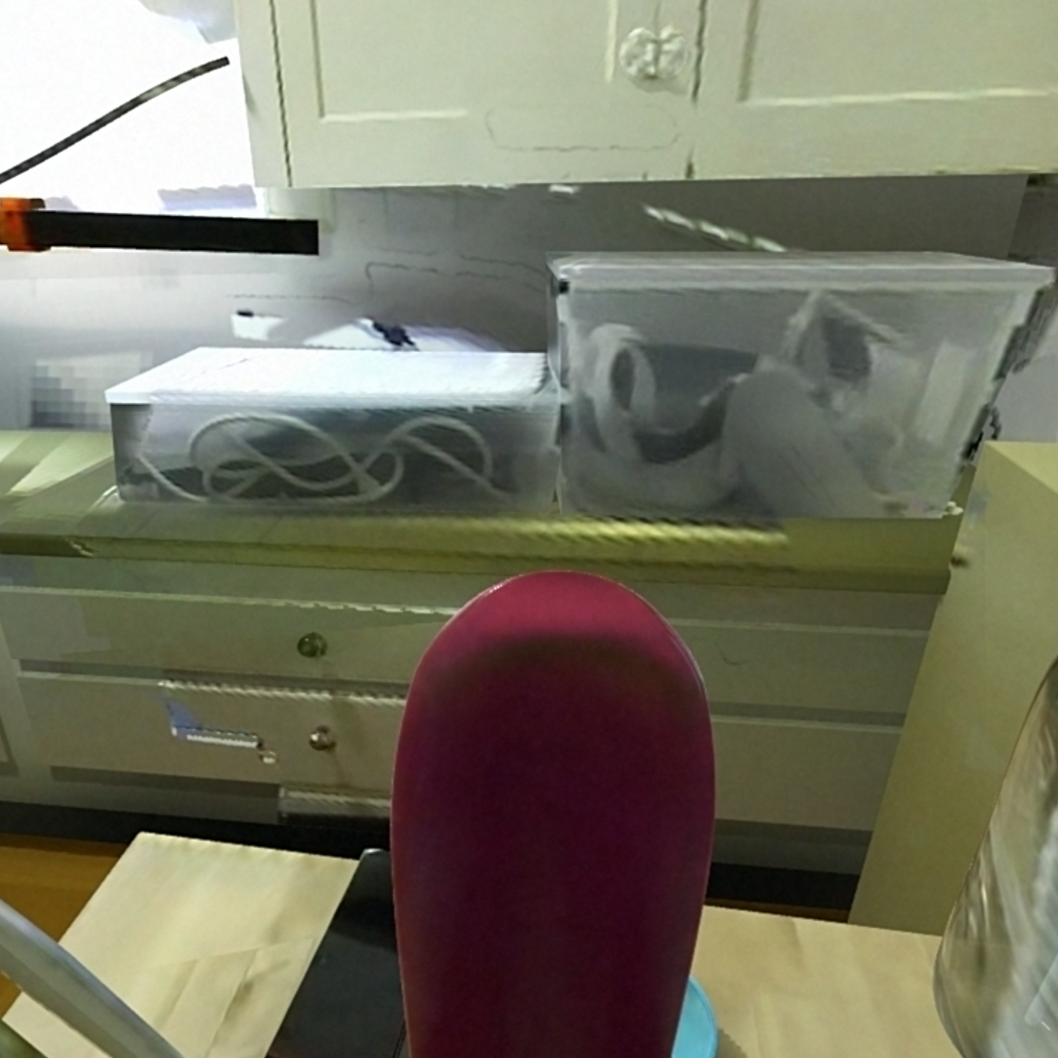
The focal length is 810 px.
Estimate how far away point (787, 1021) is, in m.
0.33
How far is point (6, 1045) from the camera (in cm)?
11.0
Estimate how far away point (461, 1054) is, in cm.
6.3
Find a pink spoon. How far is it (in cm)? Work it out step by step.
Pixel: (519, 938)
Endpoints: (396, 922), (700, 922)
Size in pixels = 700 − 396 = 304 px
Actual size ≈ 2.2 cm
Depth = focal length × actual size / size in pixels = 810 × 2.2 / 304 = 5.9 cm
